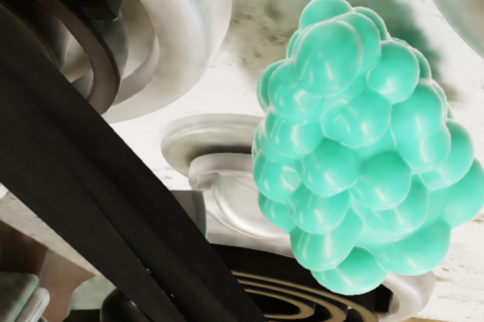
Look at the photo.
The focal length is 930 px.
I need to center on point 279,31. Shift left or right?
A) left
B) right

A) left

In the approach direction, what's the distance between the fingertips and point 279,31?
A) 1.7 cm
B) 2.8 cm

A) 1.7 cm

